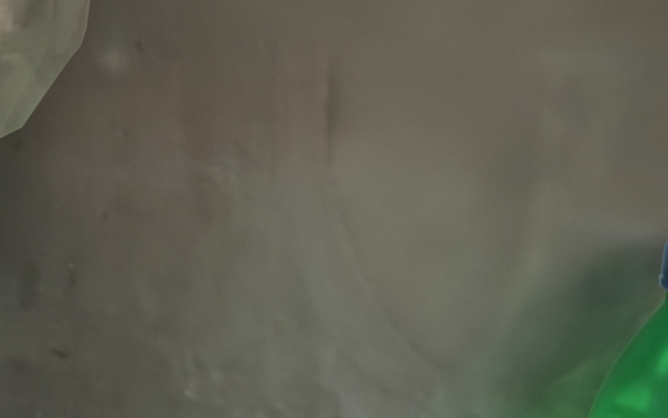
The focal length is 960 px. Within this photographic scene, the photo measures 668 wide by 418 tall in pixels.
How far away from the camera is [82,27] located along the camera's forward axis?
0.13 meters

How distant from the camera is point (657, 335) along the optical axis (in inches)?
14.57

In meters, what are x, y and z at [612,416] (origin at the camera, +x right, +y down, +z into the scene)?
(0.107, 0.080, 0.373)

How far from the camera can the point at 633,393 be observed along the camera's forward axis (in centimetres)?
36.8

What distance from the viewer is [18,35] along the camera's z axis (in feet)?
0.39

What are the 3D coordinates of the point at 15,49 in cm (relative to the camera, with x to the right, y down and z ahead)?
(-3.9, -2.0, 11.9)

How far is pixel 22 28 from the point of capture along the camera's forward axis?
118mm

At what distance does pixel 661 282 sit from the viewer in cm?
37.3

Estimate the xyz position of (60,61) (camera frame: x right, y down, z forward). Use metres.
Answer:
(-0.037, -0.020, 0.131)

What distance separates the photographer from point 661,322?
37.2 cm

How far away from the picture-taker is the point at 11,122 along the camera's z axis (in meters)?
0.13

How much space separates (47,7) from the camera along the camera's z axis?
0.12 m

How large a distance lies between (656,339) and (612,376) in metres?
0.03
